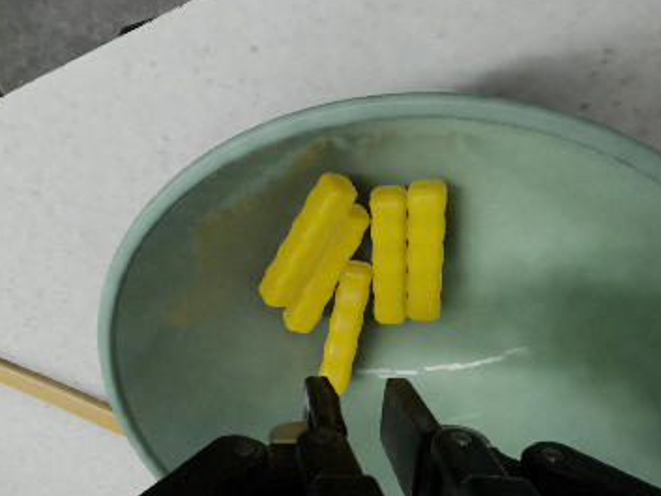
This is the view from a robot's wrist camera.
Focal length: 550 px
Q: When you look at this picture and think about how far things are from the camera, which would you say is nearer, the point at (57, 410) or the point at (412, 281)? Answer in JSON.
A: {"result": "point at (412, 281)"}
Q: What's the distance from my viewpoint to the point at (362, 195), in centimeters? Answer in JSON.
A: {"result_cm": 19.3}
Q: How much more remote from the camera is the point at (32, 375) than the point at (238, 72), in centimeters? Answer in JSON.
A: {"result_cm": 8.6}
